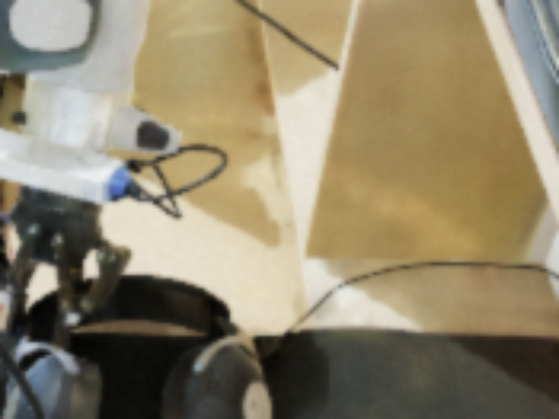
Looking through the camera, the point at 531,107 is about 600 mm away.
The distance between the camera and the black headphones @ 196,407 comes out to 921 mm.
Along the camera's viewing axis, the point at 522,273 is 1192 mm out.
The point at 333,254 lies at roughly 1167 mm from the camera.
